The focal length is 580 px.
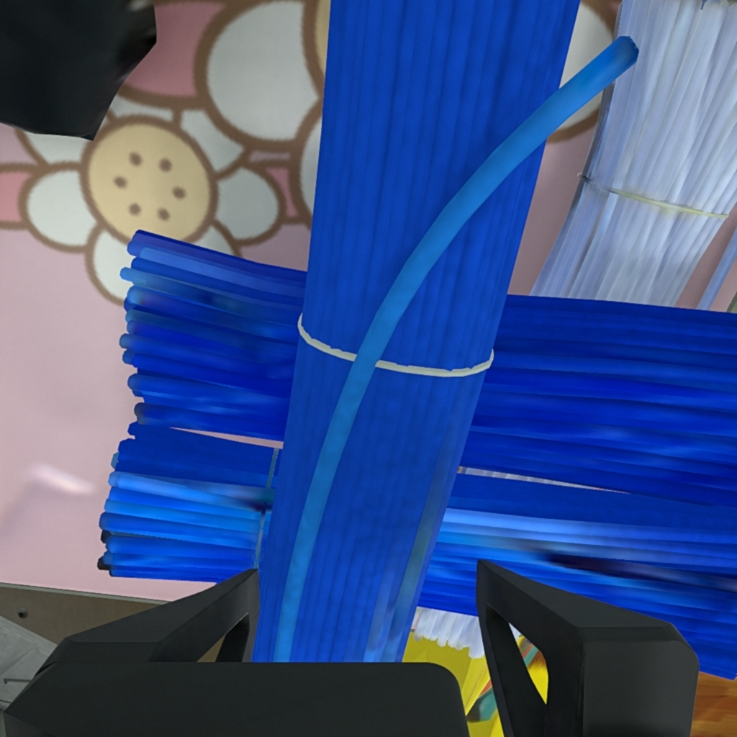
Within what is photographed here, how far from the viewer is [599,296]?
0.222m

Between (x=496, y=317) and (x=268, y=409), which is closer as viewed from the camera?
(x=496, y=317)

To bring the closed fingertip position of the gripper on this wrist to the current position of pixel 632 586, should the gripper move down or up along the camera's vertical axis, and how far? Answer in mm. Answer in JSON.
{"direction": "down", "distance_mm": 21}

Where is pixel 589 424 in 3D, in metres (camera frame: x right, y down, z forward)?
(0.074, 0.019, 0.196)

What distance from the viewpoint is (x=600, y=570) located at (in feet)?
0.741

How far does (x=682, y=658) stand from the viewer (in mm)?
98

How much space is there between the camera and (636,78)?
0.196 metres

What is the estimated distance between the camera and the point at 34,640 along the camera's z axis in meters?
0.486

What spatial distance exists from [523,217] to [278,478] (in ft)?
0.323

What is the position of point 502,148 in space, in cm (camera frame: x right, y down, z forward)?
(2.5, -4.2, 11.0)

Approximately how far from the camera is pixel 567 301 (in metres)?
0.194

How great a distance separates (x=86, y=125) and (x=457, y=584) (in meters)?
0.218

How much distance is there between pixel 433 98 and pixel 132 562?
0.186 m

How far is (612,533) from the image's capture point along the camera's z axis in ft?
0.749

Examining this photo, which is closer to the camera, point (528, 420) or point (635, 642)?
point (635, 642)

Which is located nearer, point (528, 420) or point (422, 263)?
point (422, 263)

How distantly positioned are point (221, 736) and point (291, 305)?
0.398ft

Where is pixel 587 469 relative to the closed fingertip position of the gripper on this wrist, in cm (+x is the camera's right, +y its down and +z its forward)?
(7.9, -2.9, 3.3)

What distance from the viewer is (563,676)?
0.347 ft

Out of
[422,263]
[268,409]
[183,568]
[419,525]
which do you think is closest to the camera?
[422,263]

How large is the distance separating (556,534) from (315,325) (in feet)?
0.471

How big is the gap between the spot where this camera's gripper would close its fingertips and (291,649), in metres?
0.036

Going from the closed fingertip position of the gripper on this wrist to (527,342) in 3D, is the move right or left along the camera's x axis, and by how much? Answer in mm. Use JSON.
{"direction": "right", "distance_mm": 50}

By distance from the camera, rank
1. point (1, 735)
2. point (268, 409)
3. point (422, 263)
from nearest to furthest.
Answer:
point (422, 263), point (268, 409), point (1, 735)

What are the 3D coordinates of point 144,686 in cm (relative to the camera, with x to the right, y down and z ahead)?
(-3.6, 5.1, 9.2)

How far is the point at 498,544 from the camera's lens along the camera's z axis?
0.224 metres

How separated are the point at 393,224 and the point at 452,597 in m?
0.168
